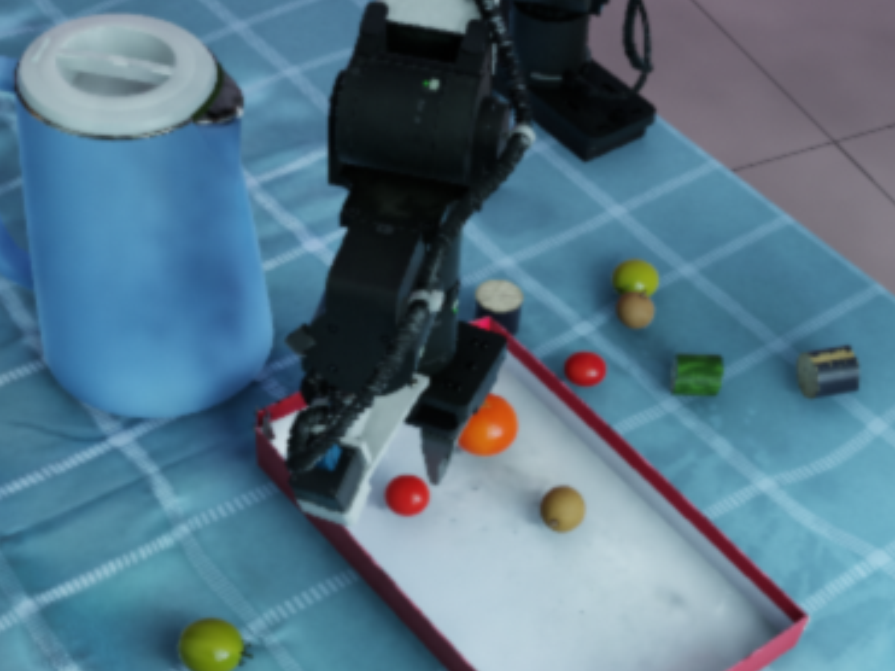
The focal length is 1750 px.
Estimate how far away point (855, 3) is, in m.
2.670
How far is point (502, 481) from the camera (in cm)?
111.4
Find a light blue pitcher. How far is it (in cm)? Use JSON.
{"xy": [117, 117], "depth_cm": 98.8}
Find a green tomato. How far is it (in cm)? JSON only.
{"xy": [215, 640], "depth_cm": 97.4}
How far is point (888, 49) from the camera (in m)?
2.589
